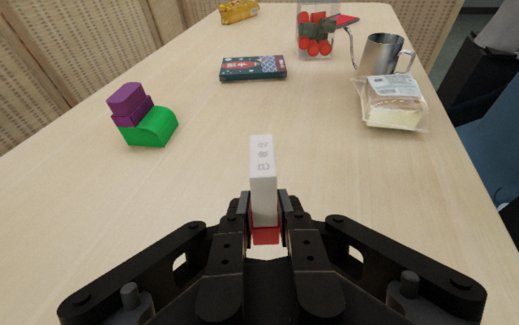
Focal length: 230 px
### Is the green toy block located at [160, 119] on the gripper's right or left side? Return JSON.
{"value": "left"}

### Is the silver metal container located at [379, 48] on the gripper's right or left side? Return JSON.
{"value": "right"}

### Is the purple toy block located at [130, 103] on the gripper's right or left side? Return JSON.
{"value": "left"}

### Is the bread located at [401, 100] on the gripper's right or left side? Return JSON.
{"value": "right"}

